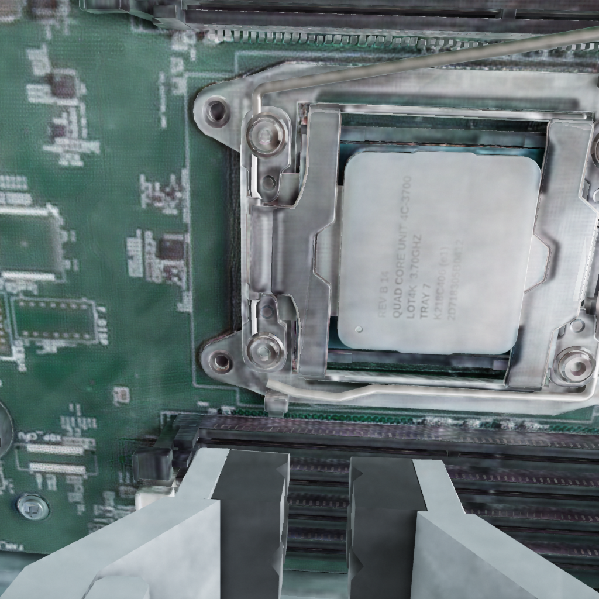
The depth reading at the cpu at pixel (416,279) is 11.5 centimeters.
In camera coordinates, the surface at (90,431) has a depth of 14.0 centimeters.
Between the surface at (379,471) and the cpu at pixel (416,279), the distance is 4.7 centimeters.
